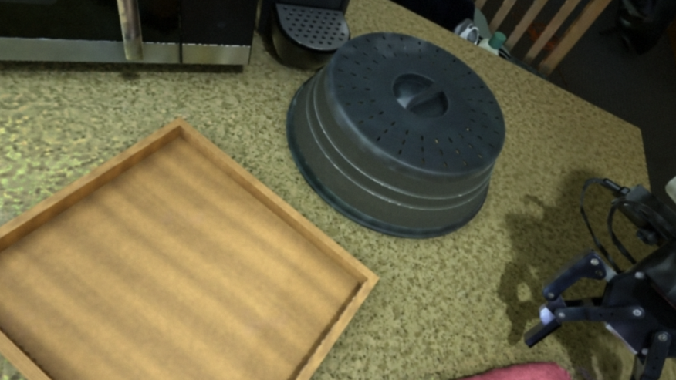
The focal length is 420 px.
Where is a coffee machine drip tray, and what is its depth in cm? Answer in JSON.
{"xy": [302, 38], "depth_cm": 48.8}
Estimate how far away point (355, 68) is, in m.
0.448
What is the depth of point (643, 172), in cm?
65.1
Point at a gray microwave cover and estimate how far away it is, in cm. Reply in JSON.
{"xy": [403, 81], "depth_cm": 47.6}
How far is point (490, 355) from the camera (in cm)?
40.1
